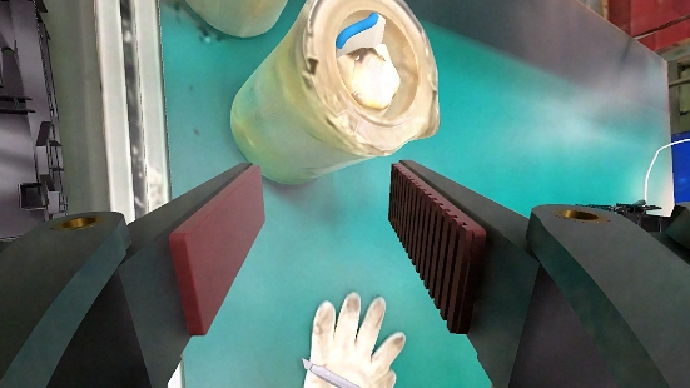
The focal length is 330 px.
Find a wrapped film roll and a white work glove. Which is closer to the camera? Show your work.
Wrapped film roll: pixel (301, 127), depth ~ 23.8 cm
White work glove: pixel (351, 367), depth ~ 39.2 cm
Comparison: 23.8 < 39.2
Answer: wrapped film roll
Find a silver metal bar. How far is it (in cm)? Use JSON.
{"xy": [334, 378], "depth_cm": 37.6}
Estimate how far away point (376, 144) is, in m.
0.230
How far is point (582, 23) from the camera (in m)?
0.759
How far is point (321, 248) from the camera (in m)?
0.387
